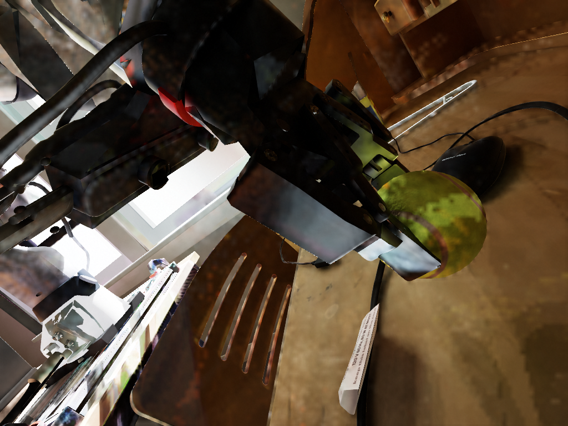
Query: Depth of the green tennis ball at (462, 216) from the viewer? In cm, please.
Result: 13.3
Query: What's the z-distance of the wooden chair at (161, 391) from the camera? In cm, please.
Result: 32.6
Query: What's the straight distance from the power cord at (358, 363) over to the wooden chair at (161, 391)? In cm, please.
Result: 27.3
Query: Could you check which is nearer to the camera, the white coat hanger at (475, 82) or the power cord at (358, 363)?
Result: power cord
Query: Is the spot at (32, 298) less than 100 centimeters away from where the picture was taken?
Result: yes
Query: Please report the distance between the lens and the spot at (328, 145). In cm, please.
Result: 13.0
